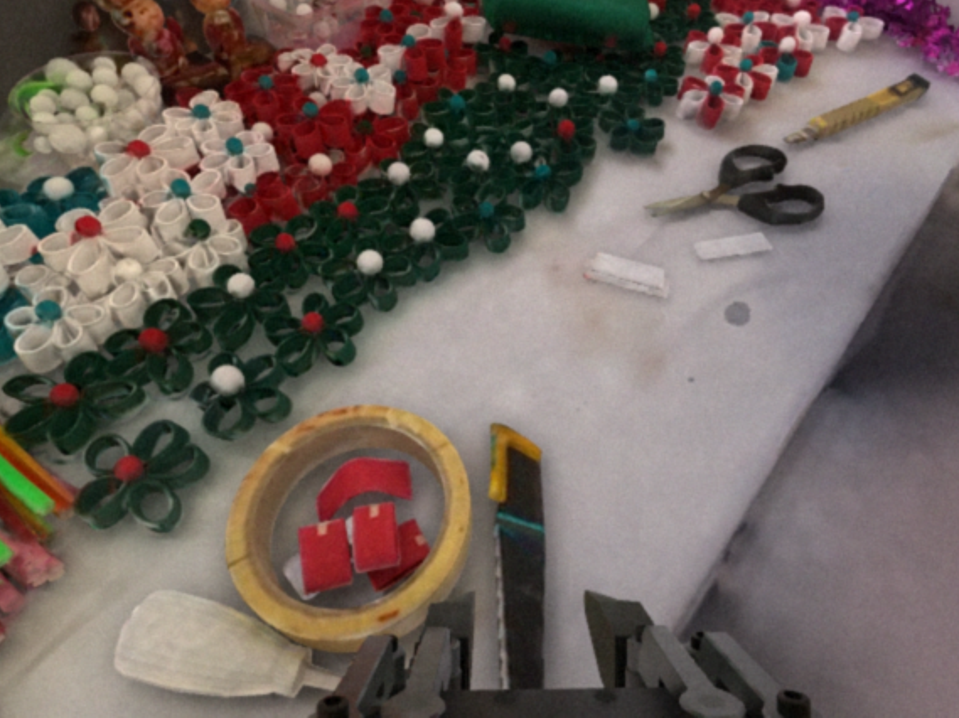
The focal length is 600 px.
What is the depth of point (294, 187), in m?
0.37
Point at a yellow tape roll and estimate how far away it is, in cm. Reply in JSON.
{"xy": [253, 535], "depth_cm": 22.6}
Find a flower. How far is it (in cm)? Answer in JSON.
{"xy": [246, 388], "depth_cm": 27.1}
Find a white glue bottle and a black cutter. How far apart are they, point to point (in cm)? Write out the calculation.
White glue bottle: pixel (241, 644), depth ≈ 20.5 cm
Black cutter: pixel (518, 668), depth ≈ 21.4 cm
Gap across the image ≈ 9.5 cm
Depth gap = 21.4 − 20.5 = 0.9 cm
Total distance = √(gap across the image² + depth gap²) = √(9.5² + 0.9²) = 9.5 cm
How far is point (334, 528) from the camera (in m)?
0.24
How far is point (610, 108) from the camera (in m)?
0.44
